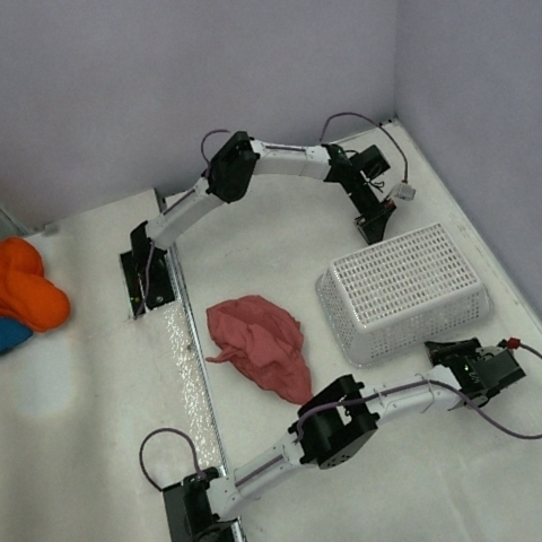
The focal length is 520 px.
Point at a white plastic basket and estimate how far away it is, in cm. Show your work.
Position in the image: (355, 358)
Edge pixels: (327, 322), (474, 267)
Size in pixels = √((474 - 327)² + (322 - 267)²) = 157 px
Physical size ≈ 34.2 cm
Depth = focal length × physical size / size in pixels = 520 × 34.2 / 157 = 113.3 cm
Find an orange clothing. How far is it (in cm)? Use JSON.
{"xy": [6, 289], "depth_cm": 120.9}
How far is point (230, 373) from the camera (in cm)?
114.1
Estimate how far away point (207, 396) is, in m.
1.120
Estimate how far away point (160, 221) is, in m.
1.157
